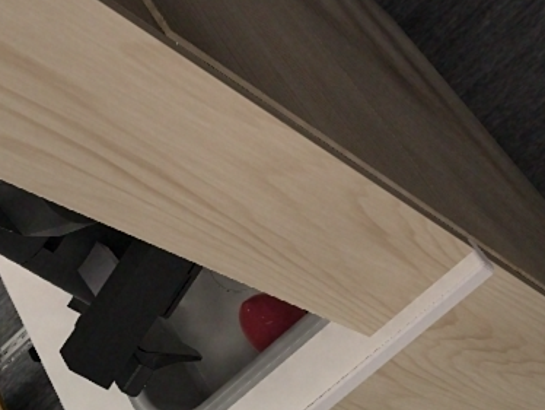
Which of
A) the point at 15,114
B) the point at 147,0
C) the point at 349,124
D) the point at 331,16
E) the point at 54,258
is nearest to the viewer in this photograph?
the point at 15,114

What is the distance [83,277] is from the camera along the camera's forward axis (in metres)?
0.682

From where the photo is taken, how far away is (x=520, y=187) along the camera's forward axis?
123.6cm

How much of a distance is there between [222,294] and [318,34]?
19.1 centimetres

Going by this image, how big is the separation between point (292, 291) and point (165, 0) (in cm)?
19.7

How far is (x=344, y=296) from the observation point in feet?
2.194

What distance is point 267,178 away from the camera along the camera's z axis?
54.9 cm

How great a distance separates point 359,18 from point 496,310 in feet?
1.474

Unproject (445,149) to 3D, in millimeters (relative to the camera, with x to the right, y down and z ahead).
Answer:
(128, -41, 928)

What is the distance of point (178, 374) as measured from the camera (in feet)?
2.753

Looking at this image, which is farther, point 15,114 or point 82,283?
point 82,283

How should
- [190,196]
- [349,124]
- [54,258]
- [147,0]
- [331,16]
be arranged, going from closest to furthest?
[147,0], [190,196], [349,124], [54,258], [331,16]

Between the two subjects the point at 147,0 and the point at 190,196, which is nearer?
the point at 147,0

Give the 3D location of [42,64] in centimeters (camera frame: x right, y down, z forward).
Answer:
(-8.0, -4.9, 42.8)

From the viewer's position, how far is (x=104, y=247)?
2.263ft

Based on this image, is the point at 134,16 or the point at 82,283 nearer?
the point at 134,16

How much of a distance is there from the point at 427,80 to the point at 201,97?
31.85 inches

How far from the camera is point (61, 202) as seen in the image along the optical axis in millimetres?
489

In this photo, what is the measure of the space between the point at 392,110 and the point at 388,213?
0.229 meters

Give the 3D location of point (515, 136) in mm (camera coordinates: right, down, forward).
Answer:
(275, -78, 1419)

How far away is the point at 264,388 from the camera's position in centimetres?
74.8

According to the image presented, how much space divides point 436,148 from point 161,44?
1.526 ft

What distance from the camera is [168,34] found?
1.516 ft
